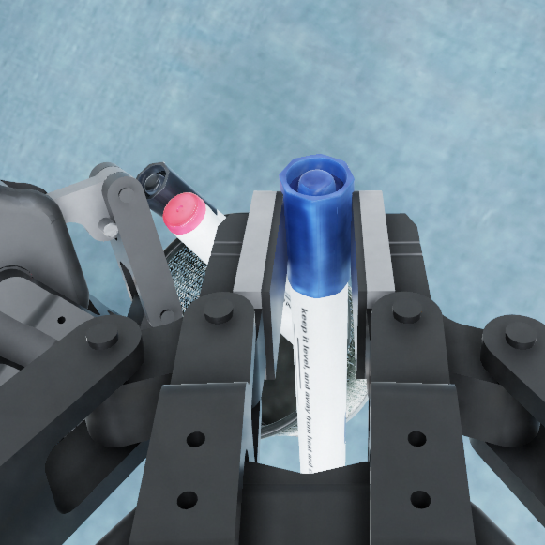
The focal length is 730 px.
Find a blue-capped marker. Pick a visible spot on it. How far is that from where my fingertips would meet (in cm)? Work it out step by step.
Where the fingertips would meet: at (318, 243), depth ≈ 16.2 cm
Blue-capped marker: at (314, 416), depth ≈ 20.5 cm
Ahead = object depth - fingertip depth = 20.5 - 16.2 = 4.3 cm
Right of the fingertips ≈ -0.2 cm
Down from the fingertips ≈ 5.2 cm
Total distance = sqrt(ahead^2 + right^2 + down^2) = sqrt(4.3^2 + (-0.2)^2 + 5.2^2) = 6.8 cm
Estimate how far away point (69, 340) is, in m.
0.119
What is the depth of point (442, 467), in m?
0.093
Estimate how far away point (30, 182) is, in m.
0.465
